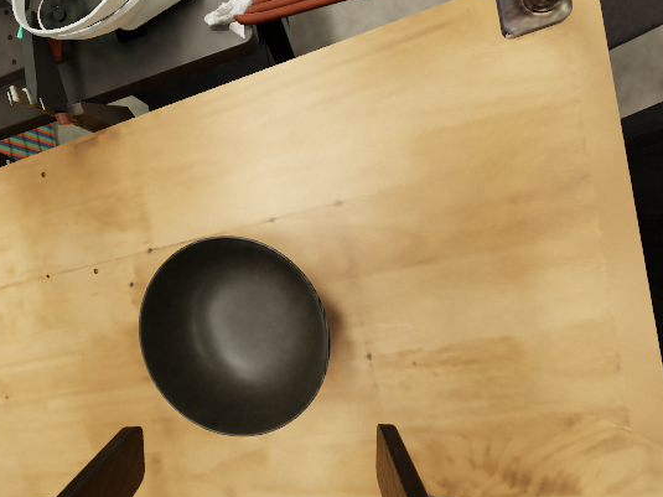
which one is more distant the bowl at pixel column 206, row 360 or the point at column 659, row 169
point at column 659, row 169
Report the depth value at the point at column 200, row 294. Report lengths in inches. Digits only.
11.1
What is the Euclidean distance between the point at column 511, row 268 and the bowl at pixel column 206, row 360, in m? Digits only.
0.304
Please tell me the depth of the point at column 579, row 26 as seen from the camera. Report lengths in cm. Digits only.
26.6
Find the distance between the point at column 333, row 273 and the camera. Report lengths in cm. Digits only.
28.6
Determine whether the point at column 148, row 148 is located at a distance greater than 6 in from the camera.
yep
